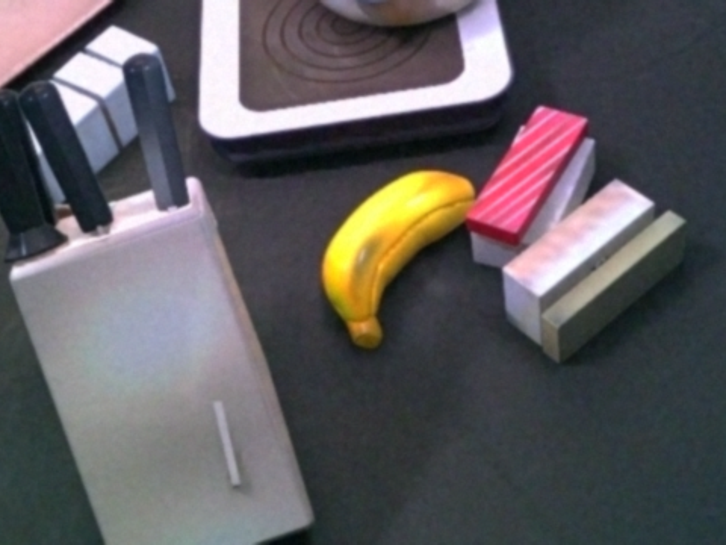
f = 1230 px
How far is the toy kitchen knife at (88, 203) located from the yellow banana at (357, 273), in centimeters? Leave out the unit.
14.7
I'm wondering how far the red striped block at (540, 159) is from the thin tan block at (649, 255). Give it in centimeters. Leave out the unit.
6.7
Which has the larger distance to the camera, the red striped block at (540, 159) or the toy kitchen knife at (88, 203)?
red striped block
